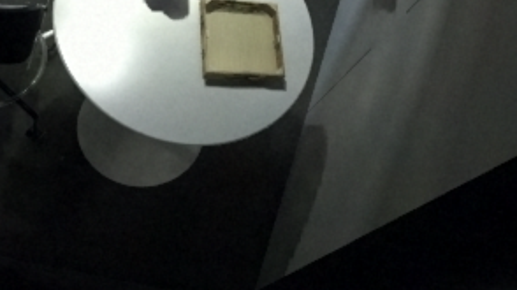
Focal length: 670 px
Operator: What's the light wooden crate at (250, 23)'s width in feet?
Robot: 1.0
